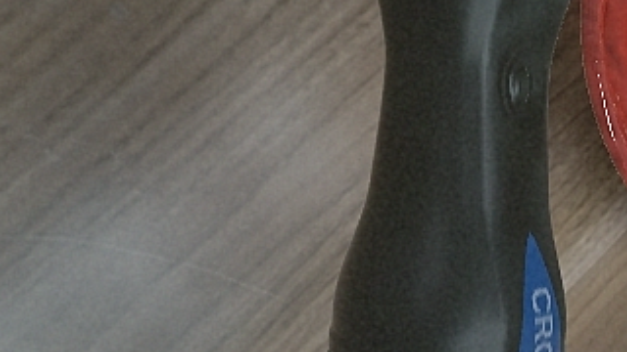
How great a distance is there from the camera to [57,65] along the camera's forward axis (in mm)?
276

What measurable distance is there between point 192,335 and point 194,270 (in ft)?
0.062

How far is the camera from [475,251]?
0.390 feet

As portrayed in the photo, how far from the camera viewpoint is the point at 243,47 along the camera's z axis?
29.1 cm

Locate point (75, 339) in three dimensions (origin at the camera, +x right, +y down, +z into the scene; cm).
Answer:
(-6.5, 4.6, 27.9)

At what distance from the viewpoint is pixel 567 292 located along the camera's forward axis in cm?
32.7

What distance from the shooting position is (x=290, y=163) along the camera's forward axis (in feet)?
0.972

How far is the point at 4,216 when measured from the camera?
273 mm

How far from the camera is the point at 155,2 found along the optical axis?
11.16 inches

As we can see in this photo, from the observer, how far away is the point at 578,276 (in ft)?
1.076

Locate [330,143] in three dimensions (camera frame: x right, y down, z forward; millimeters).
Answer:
(5, -10, 300)

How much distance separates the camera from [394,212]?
124 millimetres

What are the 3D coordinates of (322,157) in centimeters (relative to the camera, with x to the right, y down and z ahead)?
(0.3, -0.6, 29.9)
